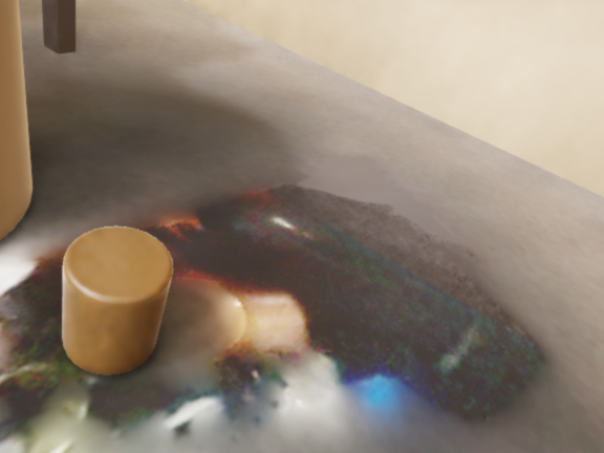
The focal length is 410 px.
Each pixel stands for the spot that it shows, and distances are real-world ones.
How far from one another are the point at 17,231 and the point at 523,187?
107.0cm

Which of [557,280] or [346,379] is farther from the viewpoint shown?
[557,280]

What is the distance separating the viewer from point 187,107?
0.815m

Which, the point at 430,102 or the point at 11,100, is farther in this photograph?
the point at 430,102

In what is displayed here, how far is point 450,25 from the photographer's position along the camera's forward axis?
1180mm

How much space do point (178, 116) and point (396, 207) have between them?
44.3cm

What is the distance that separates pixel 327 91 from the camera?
117.5 cm

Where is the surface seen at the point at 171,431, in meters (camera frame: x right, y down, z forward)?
(-0.110, 0.172, 0.337)

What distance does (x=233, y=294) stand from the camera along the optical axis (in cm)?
47.7

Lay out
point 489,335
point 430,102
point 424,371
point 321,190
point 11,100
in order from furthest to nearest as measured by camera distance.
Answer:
point 430,102 > point 321,190 > point 489,335 > point 424,371 > point 11,100

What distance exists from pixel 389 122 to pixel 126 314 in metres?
0.973

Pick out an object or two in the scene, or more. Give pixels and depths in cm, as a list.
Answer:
- small brown cylinder (117,277): 30.7 cm

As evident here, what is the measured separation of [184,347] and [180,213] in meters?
0.214

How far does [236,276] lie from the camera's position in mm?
501

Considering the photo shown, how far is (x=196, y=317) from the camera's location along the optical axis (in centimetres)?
43.4

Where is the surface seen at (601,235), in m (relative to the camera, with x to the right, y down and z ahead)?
(0.655, 0.020, 0.983)

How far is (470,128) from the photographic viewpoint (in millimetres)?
1269

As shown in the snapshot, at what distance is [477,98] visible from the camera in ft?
4.027
